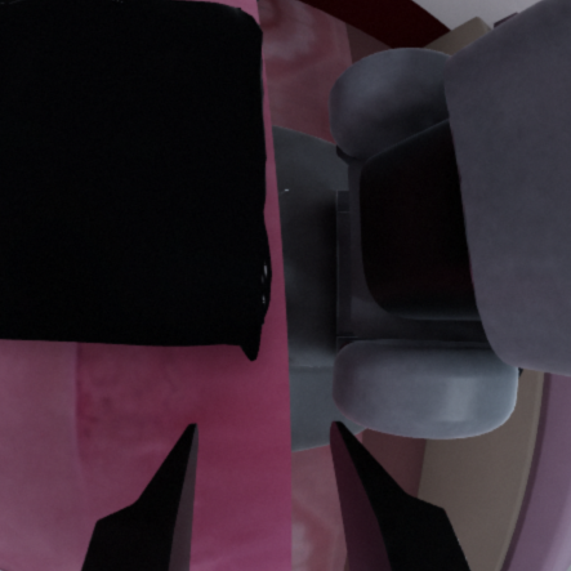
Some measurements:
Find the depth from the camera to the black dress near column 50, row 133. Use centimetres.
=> 13.5 centimeters
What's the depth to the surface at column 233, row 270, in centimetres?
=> 17.7 centimeters
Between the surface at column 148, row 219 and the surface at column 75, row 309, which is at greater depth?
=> The surface at column 148, row 219
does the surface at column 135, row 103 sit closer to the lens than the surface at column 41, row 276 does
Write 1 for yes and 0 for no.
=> 0
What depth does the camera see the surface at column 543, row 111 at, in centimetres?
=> 10.0 centimeters
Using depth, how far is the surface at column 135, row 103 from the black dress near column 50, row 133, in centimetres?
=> 4.5 centimeters
